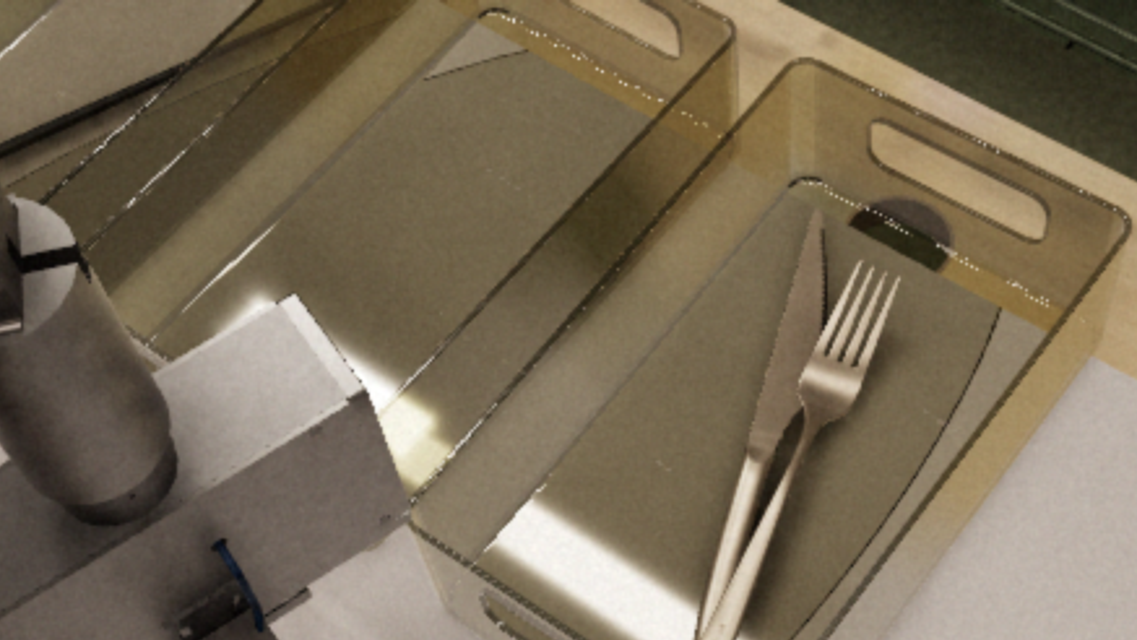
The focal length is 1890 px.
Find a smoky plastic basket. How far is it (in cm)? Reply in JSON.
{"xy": [519, 532], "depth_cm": 75.7}
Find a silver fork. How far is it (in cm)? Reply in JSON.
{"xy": [818, 381], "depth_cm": 76.9}
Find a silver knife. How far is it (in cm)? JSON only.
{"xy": [737, 532], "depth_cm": 73.6}
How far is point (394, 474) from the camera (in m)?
0.584
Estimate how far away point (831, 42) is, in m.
0.887
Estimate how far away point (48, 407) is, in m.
0.464
